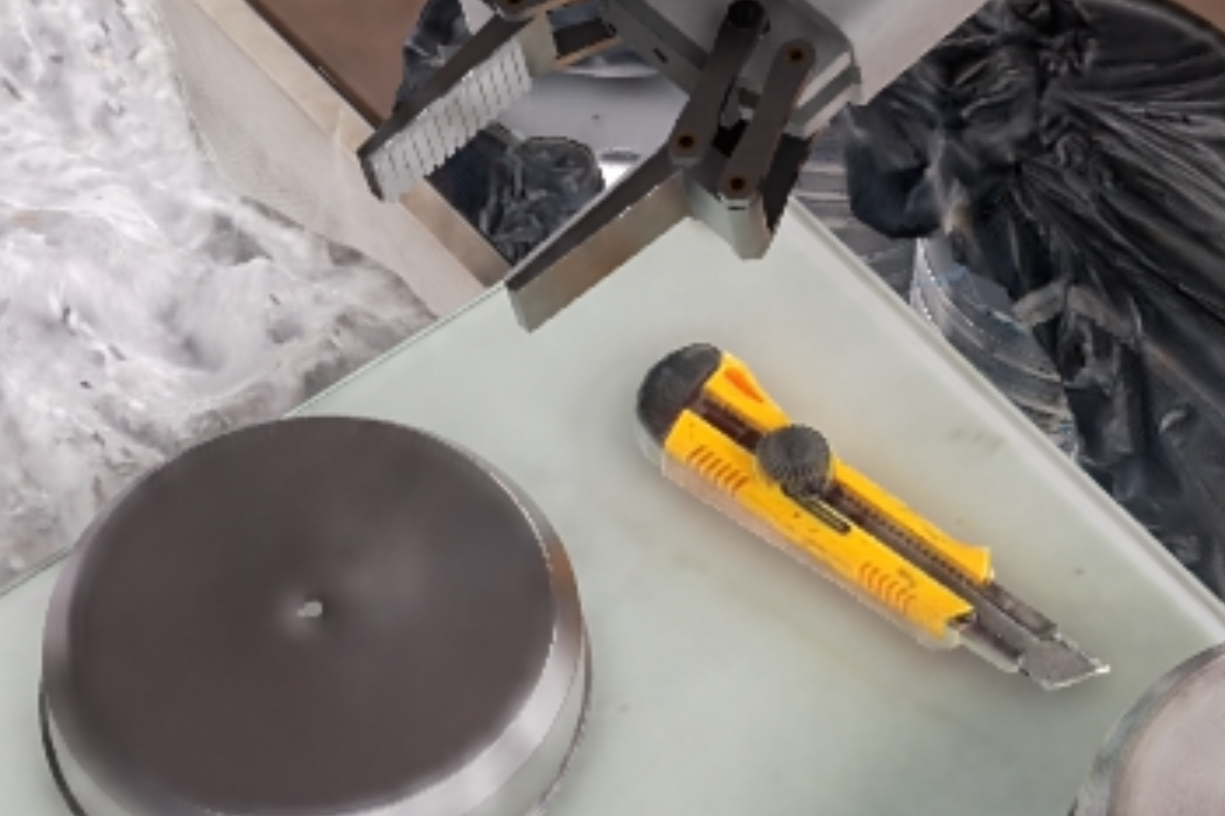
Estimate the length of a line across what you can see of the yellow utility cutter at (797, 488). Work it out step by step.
Actual span ≈ 16.2 cm
Opposite edges: (645, 374), (1060, 686)
Span in pixels = √((1060 − 645)² + (686 − 374)²) = 519 px
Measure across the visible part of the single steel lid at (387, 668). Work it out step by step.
Actual span ≈ 15.0 cm
Opposite edges: (42, 668), (590, 668)
Span in pixels = 590 − 42 = 548 px
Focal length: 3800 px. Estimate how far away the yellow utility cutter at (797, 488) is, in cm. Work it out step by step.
Depth = focal length × actual span ÷ span in pixels = 3800 × 16.2 ÷ 519 = 118.6 cm
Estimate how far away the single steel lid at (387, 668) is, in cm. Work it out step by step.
Depth = focal length × actual span ÷ span in pixels = 3800 × 15.0 ÷ 548 = 104.0 cm
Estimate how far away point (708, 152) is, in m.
1.043
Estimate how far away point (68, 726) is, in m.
1.043
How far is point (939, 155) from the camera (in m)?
1.676
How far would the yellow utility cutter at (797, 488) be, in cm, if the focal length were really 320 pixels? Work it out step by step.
Depth = focal length × actual span ÷ span in pixels = 320 × 16.2 ÷ 519 = 10.0 cm
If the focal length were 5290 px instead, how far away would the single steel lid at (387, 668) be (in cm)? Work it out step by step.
Depth = focal length × actual span ÷ span in pixels = 5290 × 15.0 ÷ 548 = 144.8 cm
